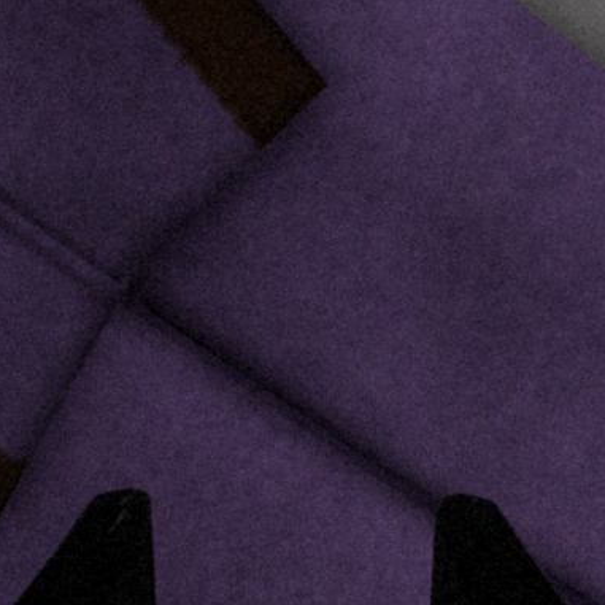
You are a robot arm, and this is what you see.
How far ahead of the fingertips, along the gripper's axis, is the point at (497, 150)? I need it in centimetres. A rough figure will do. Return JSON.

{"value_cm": 8}

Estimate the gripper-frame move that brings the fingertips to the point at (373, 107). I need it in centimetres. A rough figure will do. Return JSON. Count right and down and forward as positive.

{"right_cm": 1, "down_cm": -3, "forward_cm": 8}

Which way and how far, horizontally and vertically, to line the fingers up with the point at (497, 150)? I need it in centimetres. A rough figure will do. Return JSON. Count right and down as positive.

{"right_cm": 3, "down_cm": -2}

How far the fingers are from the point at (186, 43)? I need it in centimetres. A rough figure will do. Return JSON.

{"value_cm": 9}

